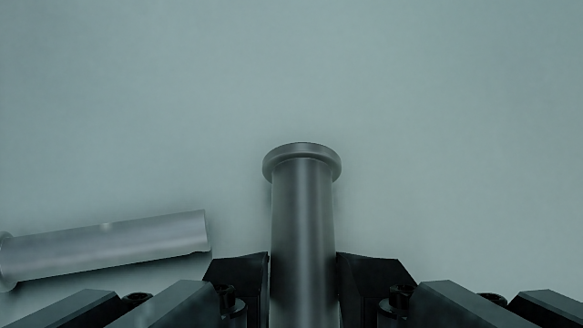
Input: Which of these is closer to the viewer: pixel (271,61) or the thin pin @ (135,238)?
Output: The thin pin @ (135,238)
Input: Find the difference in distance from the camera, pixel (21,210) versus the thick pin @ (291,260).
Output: 3.2 cm
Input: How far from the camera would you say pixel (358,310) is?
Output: 9.1 cm
